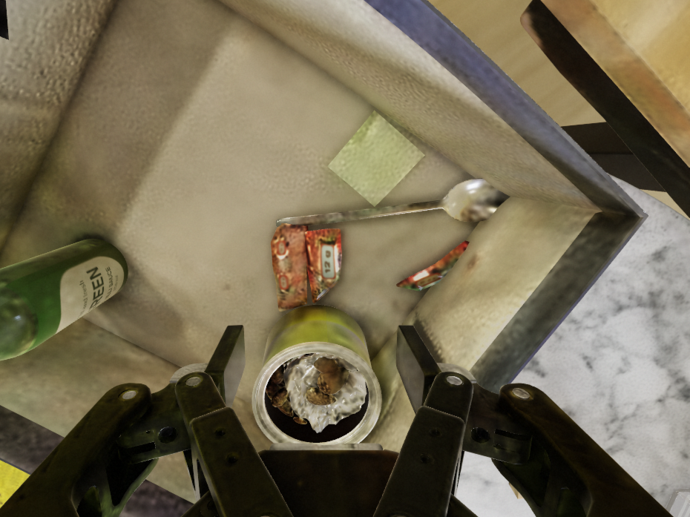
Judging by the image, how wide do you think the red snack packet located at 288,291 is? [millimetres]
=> Probably around 26 mm.
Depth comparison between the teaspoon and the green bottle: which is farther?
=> The farther one is the teaspoon.
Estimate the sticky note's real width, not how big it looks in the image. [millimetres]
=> 48 mm wide.
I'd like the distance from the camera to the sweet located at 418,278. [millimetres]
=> Around 268 mm.
